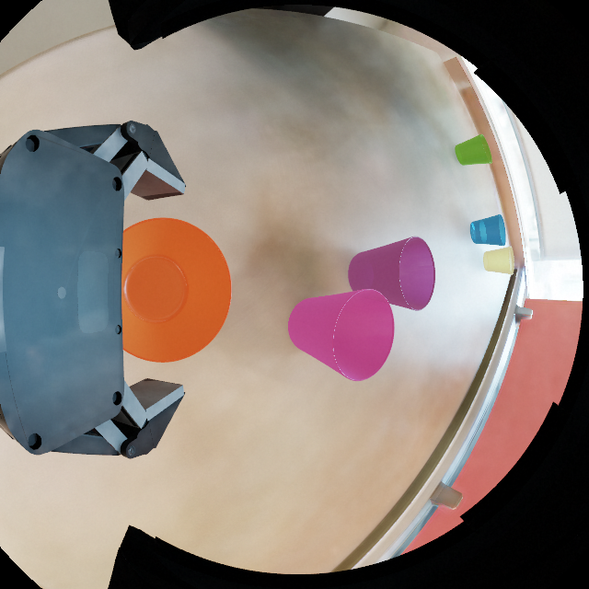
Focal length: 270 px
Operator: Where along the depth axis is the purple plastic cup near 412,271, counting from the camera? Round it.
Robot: ~30 cm.
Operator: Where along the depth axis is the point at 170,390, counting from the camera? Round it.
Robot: ~12 cm.
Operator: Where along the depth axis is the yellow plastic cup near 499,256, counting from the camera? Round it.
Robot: ~56 cm.
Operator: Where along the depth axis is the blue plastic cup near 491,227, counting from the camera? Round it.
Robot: ~49 cm.
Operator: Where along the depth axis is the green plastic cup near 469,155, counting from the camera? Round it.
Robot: ~50 cm.
